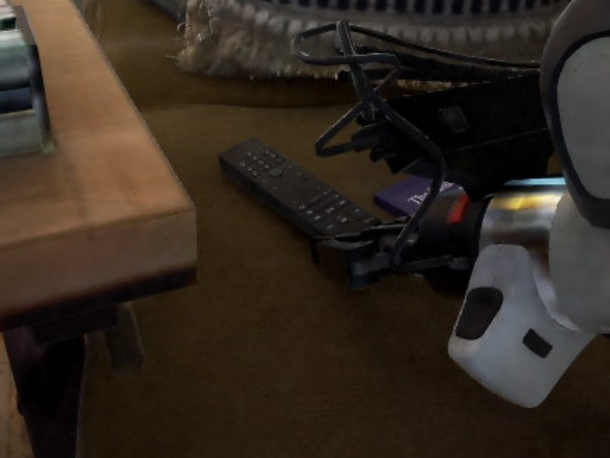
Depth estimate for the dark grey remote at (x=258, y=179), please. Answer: 625 millimeters
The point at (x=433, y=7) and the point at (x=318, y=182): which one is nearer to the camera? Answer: The point at (x=318, y=182)
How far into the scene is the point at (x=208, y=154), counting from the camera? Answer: 706 millimeters
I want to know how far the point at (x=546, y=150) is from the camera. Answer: 447 millimeters
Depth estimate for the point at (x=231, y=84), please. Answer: 843 millimeters
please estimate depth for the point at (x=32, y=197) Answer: 217 millimeters
